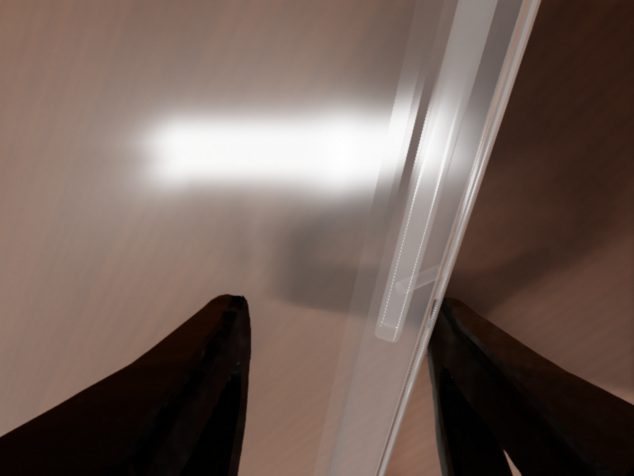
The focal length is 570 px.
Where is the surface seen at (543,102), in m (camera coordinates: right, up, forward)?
(0.033, 0.020, 0.084)

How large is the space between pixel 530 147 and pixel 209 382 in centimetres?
5.8

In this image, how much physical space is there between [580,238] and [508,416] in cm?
3.9

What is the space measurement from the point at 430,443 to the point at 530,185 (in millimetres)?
64

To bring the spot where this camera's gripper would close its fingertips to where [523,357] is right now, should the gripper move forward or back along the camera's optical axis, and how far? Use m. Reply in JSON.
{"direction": "back", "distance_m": 0.033}

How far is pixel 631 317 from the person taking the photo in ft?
0.316

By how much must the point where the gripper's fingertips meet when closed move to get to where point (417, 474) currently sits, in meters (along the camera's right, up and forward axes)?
(0.019, -0.037, 0.024)

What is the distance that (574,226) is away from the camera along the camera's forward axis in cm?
9.1

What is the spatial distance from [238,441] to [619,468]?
6.3 centimetres

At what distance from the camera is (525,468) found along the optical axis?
0.062 meters

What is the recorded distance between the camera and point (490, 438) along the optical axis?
9.1 cm

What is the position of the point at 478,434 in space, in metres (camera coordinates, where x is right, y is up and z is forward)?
(0.026, -0.032, 0.092)

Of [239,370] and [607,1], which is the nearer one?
[607,1]

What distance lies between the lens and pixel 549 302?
0.099 meters

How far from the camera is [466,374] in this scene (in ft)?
0.267

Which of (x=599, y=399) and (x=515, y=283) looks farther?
(x=515, y=283)

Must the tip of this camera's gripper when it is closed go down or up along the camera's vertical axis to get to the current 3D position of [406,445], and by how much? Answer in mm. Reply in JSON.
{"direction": "down", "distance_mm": 29}

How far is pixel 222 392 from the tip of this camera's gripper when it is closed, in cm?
2.4

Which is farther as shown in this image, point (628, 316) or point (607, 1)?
point (628, 316)

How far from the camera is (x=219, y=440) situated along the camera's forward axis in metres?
0.090

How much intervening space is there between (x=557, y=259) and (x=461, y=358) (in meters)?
0.026

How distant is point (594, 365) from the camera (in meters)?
0.103

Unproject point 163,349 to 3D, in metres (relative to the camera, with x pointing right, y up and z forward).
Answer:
(-0.020, -0.015, 0.075)

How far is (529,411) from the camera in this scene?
0.063m
